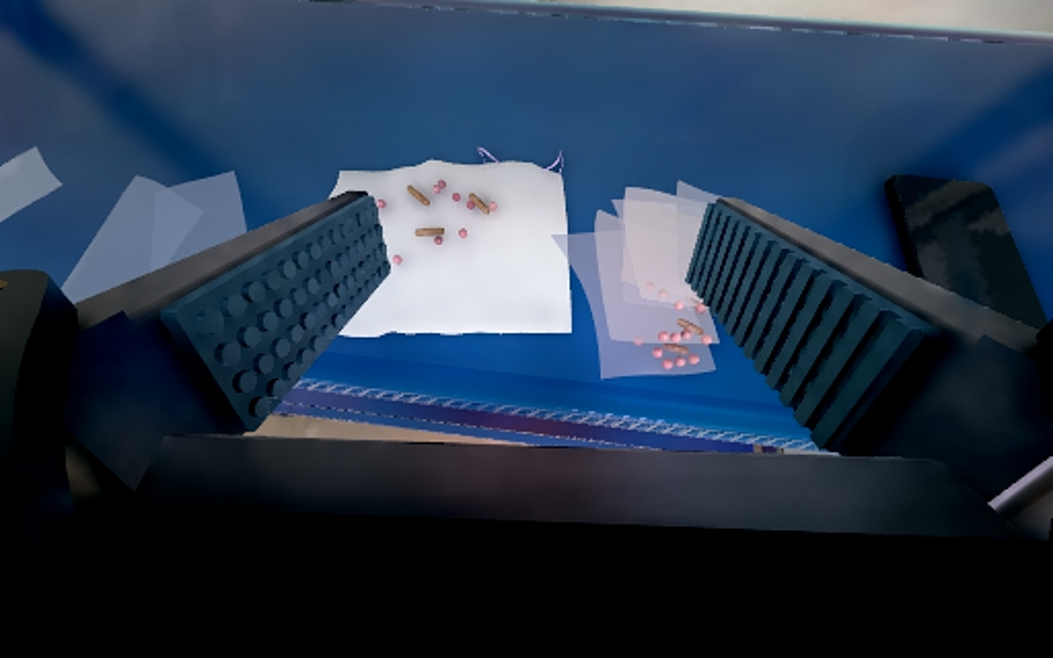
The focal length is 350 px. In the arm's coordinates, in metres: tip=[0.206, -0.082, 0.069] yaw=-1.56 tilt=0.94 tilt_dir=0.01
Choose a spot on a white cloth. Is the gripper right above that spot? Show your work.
White cloth: pixel (486, 272)
Where the gripper would land: (533, 346)
Error right in the image ≈ -0.034 m
Error up in the image ≈ 0.052 m
Image right, in the arm's axes = (cos(yaw), sin(yaw)) = (cos(-1.56), sin(-1.56)) = (0.011, -1.000)
Image up, in the arm's axes = (-sin(yaw), cos(yaw)) = (1.000, 0.011)
Move = error right × image right + error up × image up = -0.034 × (0.011, -1.000) + 0.052 × (1.000, 0.011) = (0.052, 0.035) m
Goal = tip + move = (0.206, -0.082) + (0.052, 0.035) = (0.258, -0.047) m
Distance to move = √(0.052² + 0.035²) = 0.063 m
Lined up (within 0.02 m)? 0.063 ≥ 0.02, so no
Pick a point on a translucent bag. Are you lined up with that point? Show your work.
Translucent bag: pixel (622, 313)
Where the gripper would land: (533, 346)
Error right in the image ≈ 0.054 m
Error up in the image ≈ 0.018 m
Image right, in the arm's axes = (cos(yaw), sin(yaw)) = (cos(-1.56), sin(-1.56)) = (0.011, -1.000)
Image up, in the arm's axes = (-sin(yaw), cos(yaw)) = (1.000, 0.011)
Move = error right × image right + error up × image up = 0.054 × (0.011, -1.000) + 0.018 × (1.000, 0.011) = (0.019, -0.054) m
Goal = tip + move = (0.206, -0.082) + (0.019, -0.054) = (0.225, -0.136) m
Distance to move = √(0.019² + (-0.054)²) = 0.057 m
Lined up (within 0.02 m)? 0.057 ≥ 0.02, so no
